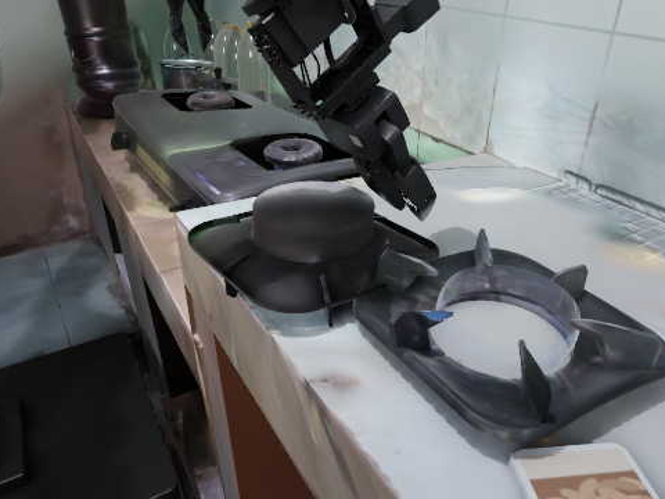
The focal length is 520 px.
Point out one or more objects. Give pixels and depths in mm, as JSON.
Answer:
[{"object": "pan support", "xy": [539, 404], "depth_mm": 342}]

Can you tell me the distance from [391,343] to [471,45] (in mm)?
710

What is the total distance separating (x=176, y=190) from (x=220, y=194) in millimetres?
208

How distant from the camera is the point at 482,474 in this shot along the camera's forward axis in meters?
0.340

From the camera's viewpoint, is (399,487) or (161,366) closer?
(399,487)

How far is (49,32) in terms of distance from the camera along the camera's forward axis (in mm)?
1830

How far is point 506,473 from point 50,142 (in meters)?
2.079

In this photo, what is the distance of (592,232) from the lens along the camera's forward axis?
0.666m

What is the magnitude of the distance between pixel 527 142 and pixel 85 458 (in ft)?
3.599

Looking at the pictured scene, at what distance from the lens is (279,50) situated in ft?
1.377

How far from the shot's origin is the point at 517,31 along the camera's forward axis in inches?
32.74

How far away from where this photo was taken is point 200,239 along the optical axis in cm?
59.1

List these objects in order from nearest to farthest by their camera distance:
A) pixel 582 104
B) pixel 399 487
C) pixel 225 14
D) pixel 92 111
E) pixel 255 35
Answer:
pixel 399 487 → pixel 255 35 → pixel 582 104 → pixel 92 111 → pixel 225 14

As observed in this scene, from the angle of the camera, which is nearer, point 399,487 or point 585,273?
point 399,487

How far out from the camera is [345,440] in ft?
1.234

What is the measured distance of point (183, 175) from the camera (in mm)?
972

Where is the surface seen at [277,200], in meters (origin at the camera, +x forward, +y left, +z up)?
(0.557, 0.058, 0.053)

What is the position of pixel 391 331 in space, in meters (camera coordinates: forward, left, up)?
(0.408, -0.047, -0.066)
